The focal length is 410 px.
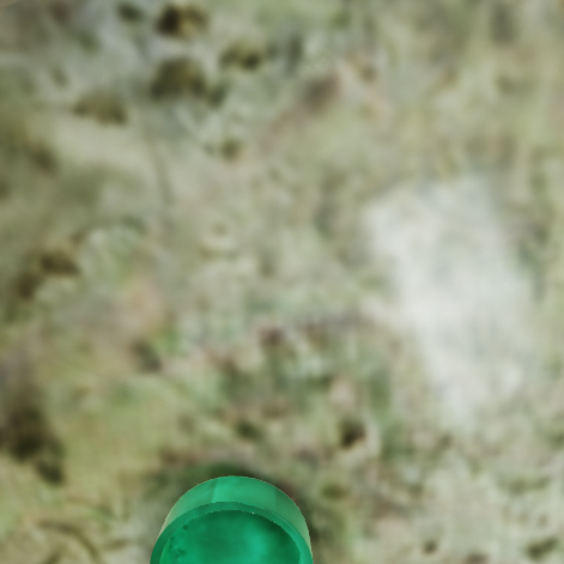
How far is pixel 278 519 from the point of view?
0.076m

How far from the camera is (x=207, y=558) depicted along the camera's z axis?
0.085 metres

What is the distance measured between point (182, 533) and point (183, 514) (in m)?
0.013

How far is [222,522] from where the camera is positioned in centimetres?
8.4

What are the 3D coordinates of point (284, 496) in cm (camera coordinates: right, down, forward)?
(0.0, 4.9, 8.4)

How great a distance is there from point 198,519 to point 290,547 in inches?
0.84

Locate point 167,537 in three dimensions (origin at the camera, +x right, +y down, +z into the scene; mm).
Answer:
(-23, 53, 76)

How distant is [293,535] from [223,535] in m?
0.018

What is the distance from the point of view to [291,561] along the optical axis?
8.5cm

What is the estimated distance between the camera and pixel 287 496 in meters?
0.085

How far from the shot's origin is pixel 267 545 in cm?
8.5

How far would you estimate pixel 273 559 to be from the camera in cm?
8.5

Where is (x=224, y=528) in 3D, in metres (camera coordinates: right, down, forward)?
(-0.013, 0.057, 0.084)

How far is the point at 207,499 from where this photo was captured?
3.03 inches

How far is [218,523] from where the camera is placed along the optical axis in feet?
0.277
